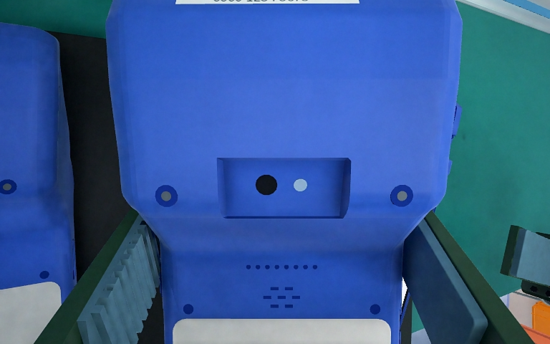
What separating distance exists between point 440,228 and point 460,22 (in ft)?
0.180

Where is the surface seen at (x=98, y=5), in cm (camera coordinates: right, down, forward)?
(-8.7, -8.2, 16.6)

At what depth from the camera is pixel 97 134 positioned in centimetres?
16.2

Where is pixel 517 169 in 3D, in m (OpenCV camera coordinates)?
(0.272, -0.003, 0.376)

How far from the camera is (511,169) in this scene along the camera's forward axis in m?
0.370

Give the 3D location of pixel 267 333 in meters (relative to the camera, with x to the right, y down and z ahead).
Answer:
(-0.002, 0.052, 0.107)

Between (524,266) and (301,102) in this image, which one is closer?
(301,102)

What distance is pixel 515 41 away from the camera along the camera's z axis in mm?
357

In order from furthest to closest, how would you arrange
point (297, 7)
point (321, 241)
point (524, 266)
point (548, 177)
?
1. point (548, 177)
2. point (524, 266)
3. point (321, 241)
4. point (297, 7)

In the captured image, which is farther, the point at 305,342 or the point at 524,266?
the point at 524,266

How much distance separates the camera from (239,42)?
0.226ft

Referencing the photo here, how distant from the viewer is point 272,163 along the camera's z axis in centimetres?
7.4

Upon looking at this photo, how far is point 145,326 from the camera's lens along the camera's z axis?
0.179 m

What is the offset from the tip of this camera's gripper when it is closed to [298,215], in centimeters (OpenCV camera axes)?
(0.4, -0.9, -3.7)

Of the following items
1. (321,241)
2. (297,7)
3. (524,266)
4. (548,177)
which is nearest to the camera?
(297,7)

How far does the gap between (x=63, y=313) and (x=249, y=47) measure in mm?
69

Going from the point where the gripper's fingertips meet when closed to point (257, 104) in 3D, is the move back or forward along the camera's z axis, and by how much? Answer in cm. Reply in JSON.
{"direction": "back", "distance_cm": 4.7}

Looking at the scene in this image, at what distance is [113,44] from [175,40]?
1.4 centimetres

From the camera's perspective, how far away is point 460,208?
1.074ft

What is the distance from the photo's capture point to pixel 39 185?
0.357 ft

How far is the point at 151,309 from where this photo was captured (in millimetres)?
180

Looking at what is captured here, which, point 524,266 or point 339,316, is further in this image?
point 524,266

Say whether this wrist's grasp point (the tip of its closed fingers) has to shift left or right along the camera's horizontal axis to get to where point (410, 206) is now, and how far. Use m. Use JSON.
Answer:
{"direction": "right", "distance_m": 0.027}

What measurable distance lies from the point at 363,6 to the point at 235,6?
2.7cm

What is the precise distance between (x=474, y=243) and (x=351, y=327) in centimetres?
29.8

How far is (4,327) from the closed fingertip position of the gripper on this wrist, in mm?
119

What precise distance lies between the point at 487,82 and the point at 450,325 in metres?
0.332
